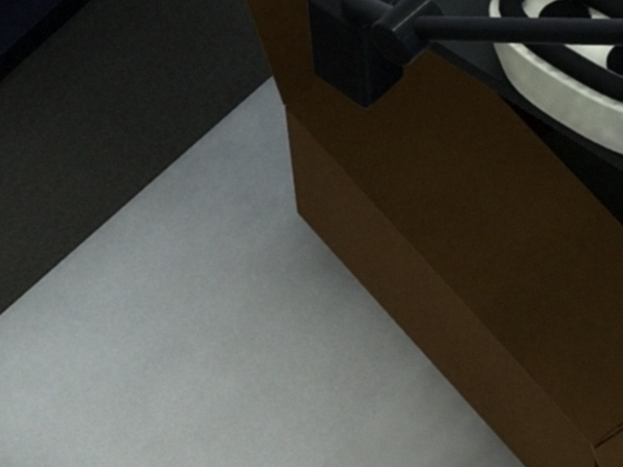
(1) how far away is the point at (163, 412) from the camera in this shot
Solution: 3.72 m
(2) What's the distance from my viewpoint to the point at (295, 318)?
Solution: 3.77 m
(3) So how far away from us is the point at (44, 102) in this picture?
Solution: 3.93 m
